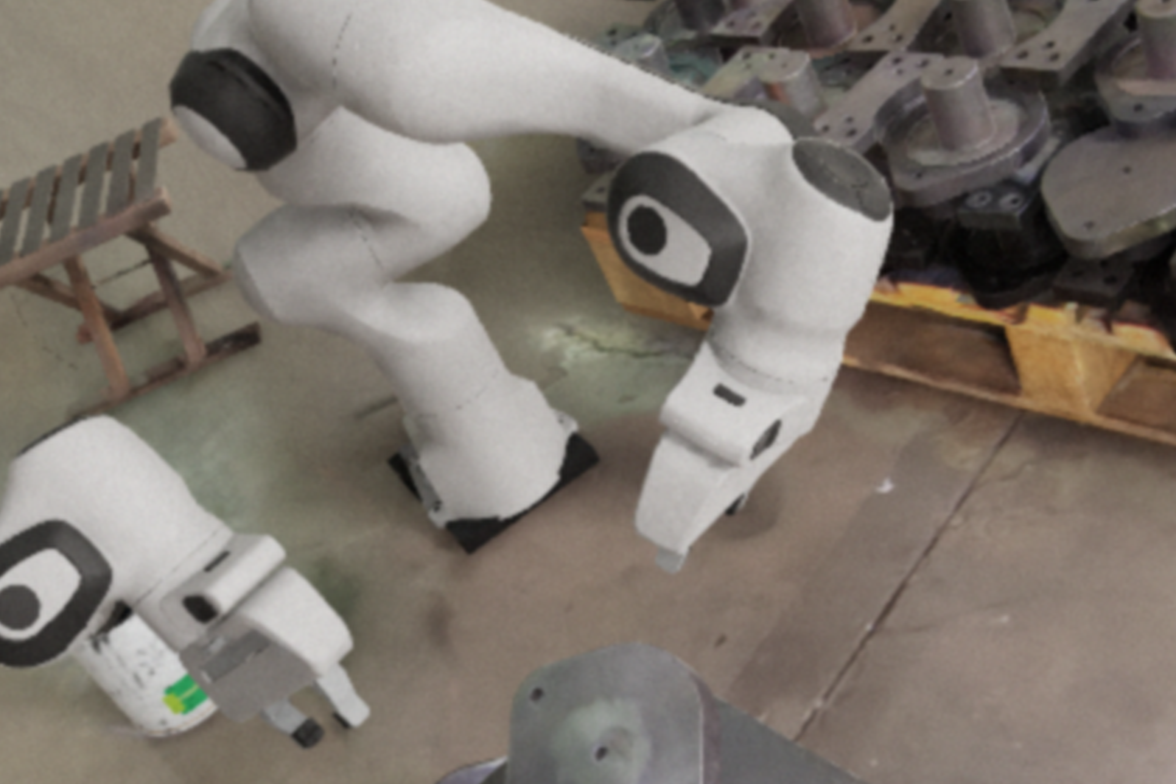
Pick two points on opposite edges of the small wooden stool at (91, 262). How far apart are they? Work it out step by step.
Actual size ≈ 32.3 cm
Opposite edges: (49, 168), (149, 391)
Apparent size = √((149 − 49)² + (391 − 168)²) = 244 px
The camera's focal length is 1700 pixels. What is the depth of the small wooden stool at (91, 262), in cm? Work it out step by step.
Depth = focal length × actual size / apparent size = 1700 × 32.3 / 244 = 225.0 cm
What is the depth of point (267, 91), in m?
1.230
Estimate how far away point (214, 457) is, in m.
2.072
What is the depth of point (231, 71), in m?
1.211
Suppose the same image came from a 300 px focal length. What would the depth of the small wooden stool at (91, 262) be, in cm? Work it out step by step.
Depth = focal length × actual size / apparent size = 300 × 32.3 / 244 = 39.7 cm
